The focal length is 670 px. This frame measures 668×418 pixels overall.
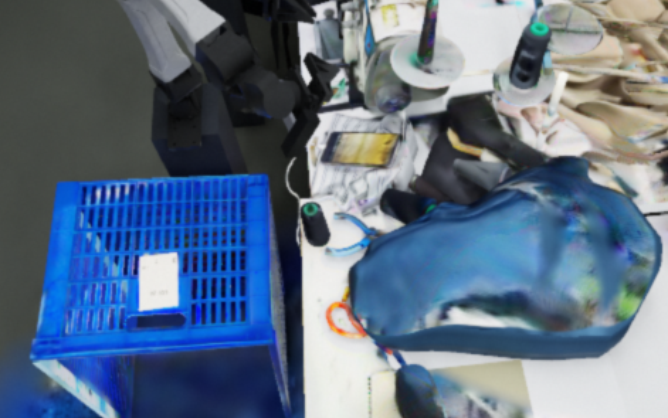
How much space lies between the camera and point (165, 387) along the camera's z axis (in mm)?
1911

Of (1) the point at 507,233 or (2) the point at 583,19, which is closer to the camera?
(1) the point at 507,233

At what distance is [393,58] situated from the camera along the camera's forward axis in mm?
1207

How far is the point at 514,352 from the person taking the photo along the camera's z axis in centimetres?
111.9

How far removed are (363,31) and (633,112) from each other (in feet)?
1.901

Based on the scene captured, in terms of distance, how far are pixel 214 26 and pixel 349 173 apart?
40.5cm

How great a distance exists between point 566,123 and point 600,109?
73mm

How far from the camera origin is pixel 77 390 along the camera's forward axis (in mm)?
1454

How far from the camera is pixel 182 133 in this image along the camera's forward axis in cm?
142.8

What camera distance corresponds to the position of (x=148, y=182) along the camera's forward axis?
145.3 centimetres

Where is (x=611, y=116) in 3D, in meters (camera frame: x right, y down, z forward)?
(0.565, -0.188, 1.342)

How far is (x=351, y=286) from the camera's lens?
3.966 feet

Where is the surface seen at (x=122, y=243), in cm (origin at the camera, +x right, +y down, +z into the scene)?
(-42.7, 7.0, 138.3)

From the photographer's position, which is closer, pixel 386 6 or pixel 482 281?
pixel 482 281

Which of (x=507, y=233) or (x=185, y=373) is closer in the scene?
(x=507, y=233)

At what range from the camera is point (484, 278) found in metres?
1.086

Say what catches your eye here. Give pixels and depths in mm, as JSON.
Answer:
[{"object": "blue plastic basket", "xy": [220, 383], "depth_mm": 1906}, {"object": "thread stand", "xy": [576, 30], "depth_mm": 1202}, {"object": "white striped cloth", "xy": [335, 183], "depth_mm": 1335}]

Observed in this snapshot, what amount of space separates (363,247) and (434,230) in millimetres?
166
